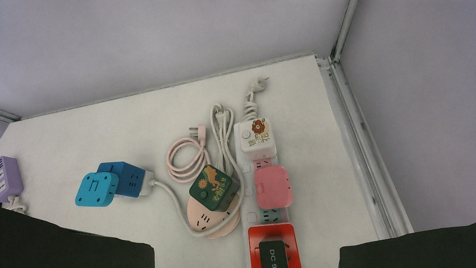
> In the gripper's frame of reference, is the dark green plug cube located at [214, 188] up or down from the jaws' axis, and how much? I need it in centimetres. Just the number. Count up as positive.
-4.5
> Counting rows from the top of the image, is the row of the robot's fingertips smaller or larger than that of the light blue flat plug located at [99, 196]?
larger
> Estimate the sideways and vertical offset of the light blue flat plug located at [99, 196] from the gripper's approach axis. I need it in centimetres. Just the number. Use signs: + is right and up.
-23.6, -6.7
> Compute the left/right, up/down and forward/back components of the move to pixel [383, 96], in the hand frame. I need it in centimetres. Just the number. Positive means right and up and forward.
26.7, 10.6, 24.7
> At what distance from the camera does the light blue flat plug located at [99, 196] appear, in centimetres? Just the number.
28.8
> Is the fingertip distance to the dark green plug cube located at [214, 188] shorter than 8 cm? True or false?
false
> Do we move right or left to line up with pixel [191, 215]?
left
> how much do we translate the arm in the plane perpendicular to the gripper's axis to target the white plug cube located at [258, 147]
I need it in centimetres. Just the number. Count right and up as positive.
2.8, 1.6
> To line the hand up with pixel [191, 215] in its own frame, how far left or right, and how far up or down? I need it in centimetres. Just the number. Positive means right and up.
-9.1, -11.4
